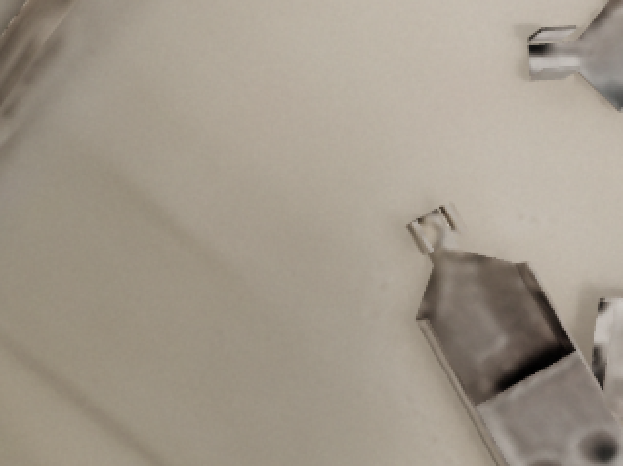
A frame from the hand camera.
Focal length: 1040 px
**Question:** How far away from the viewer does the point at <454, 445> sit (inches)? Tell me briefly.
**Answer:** It's 4.3 in away.

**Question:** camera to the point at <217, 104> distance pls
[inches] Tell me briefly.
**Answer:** I'd estimate 4.3 in.

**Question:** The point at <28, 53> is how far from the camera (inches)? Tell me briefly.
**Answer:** Looks like 4.0 in.

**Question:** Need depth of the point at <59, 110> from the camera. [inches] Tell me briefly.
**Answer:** 4.2 in or so.

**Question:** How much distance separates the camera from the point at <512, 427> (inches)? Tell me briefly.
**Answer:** Depth: 4.1 in.

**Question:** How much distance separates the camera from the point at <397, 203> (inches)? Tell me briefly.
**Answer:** The point at <397, 203> sits about 4.4 in away.

